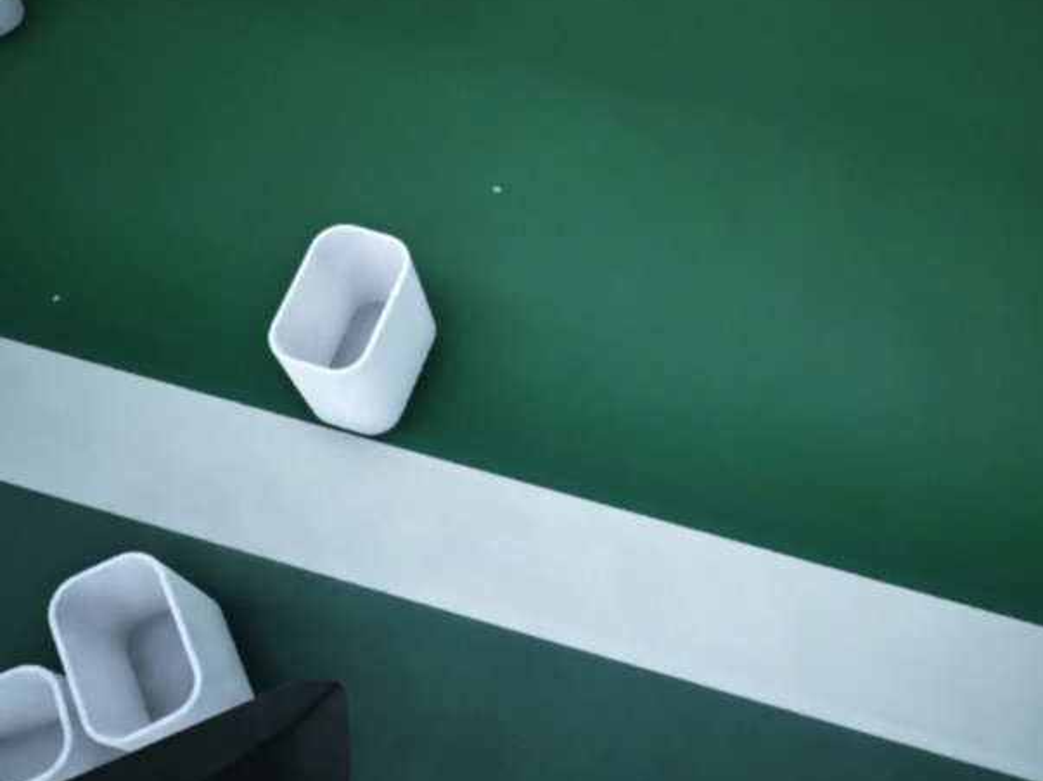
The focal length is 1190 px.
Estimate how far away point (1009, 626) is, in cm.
31.7
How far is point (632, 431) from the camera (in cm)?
34.0
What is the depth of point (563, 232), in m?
0.366
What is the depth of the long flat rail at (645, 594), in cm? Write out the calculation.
Actual span ≈ 4.0 cm
Edge pixels: (627, 663), (666, 522)
Apparent span = √((666 − 627)² + (663 − 522)²) = 146 px
Distance = focal length × actual span / apparent span = 1190 × 4.0 / 146 = 32.6 cm
